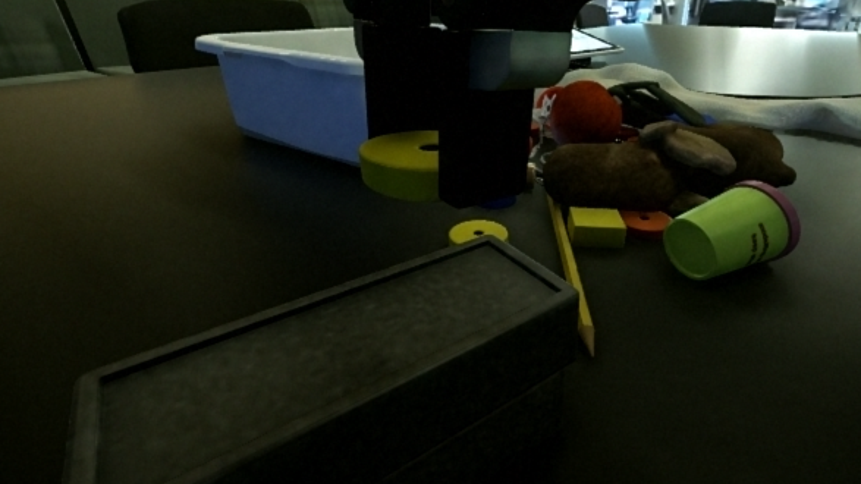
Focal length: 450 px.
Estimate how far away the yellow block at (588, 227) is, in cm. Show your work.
Real span: about 3.6 cm
Edge pixels: (567, 226), (626, 229)
Apparent span = sqrt((626 - 567)^2 + (229 - 226)^2) = 59 px
Depth = focal length * real span / apparent span = 450 * 3.6 / 59 = 27.5 cm
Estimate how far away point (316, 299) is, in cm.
13.6
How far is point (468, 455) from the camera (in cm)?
13.2
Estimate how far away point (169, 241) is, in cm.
28.2
